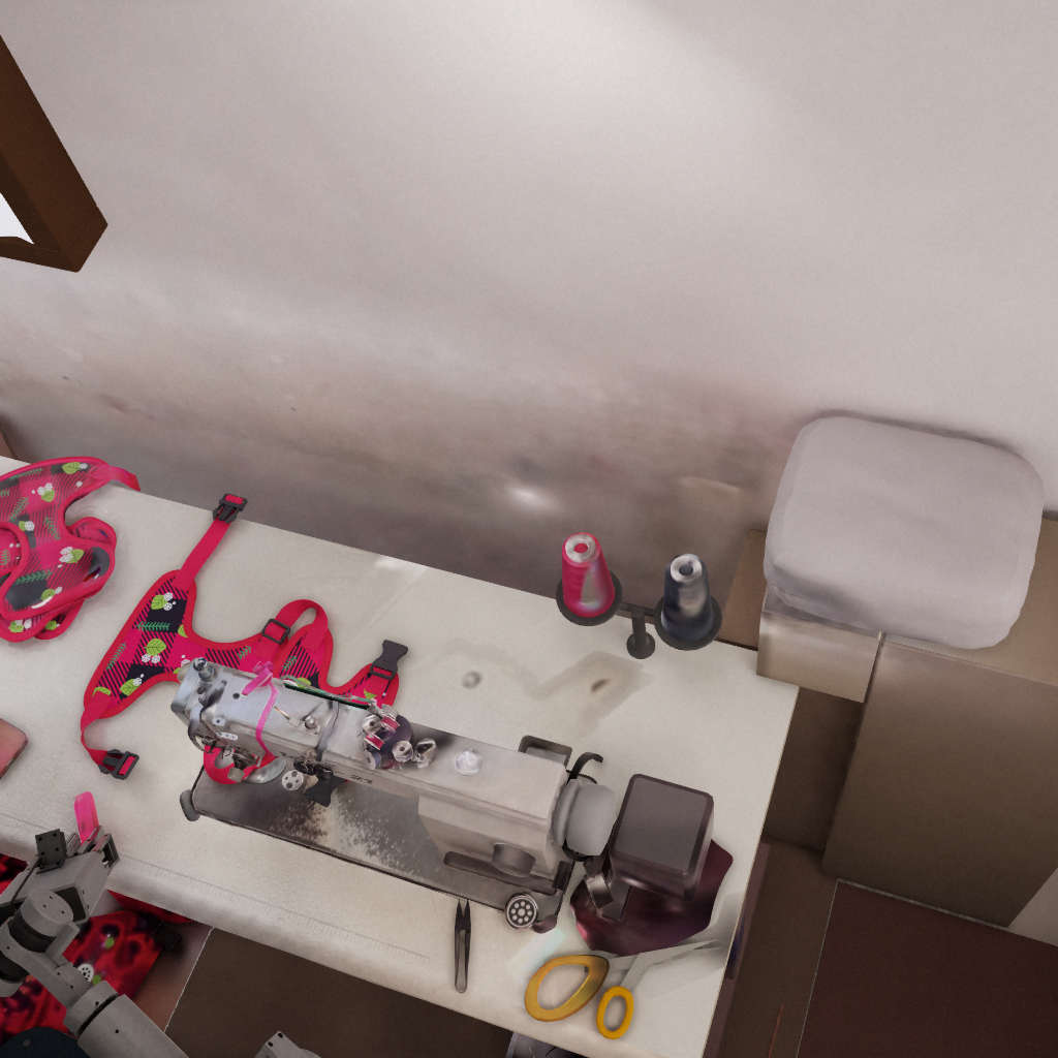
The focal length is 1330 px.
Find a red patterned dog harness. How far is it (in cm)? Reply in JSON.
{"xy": [128, 660], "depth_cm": 172.8}
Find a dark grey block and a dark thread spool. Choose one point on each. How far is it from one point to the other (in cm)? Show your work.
Dark grey block: at (674, 829), depth ≈ 141.9 cm
Dark thread spool: at (680, 610), depth ≈ 148.4 cm
Gap in the image plane ≈ 23.0 cm
Depth gap = 148.4 − 141.9 = 6.5 cm
Total distance = √(gap in the image plane² + depth gap²) = √(23.0² + 6.5²) = 23.9 cm
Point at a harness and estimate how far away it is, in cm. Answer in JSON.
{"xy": [60, 572], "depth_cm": 179.0}
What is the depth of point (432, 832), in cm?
146.0
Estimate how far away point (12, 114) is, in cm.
141.4
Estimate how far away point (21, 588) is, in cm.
178.4
